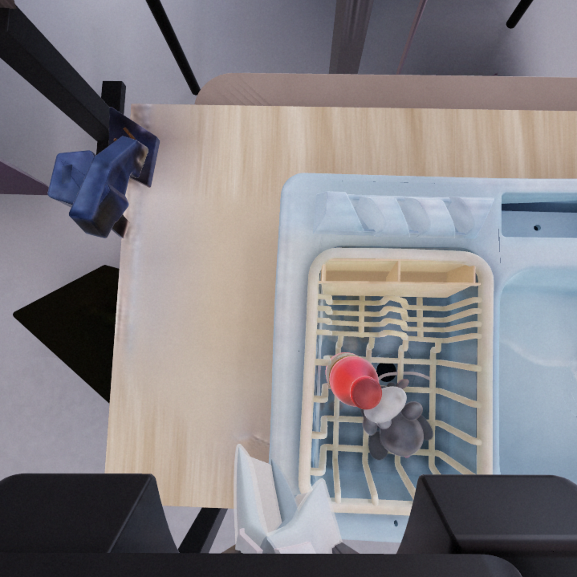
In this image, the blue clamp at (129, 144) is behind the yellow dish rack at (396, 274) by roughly 6.0 centimeters.
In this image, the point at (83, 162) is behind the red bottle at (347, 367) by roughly 6.9 centimeters.
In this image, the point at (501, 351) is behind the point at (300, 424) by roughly 5.0 centimeters.
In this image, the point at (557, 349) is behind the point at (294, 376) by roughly 4.5 centimeters.
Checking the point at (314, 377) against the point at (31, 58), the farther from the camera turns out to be the point at (31, 58).
